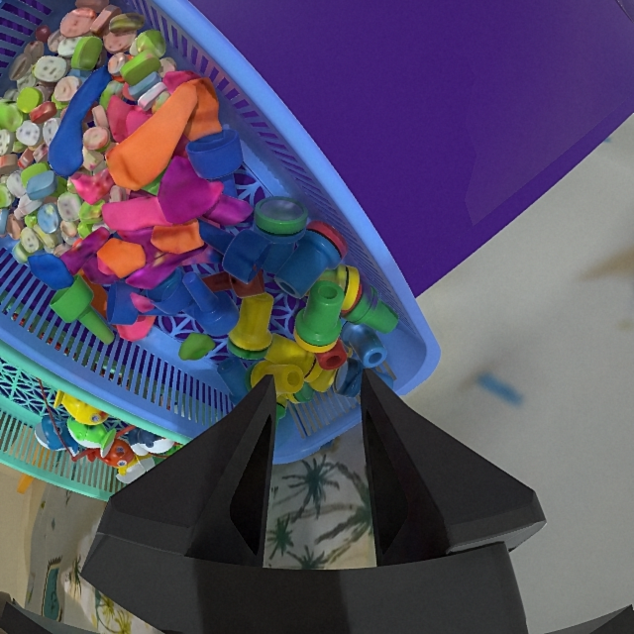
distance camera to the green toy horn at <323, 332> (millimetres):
144
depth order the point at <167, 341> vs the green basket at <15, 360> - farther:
point at <167, 341>
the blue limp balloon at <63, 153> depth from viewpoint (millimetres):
75
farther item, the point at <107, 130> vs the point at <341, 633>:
point at <107, 130>
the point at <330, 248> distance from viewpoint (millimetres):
128
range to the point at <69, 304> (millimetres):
102
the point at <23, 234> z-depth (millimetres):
90
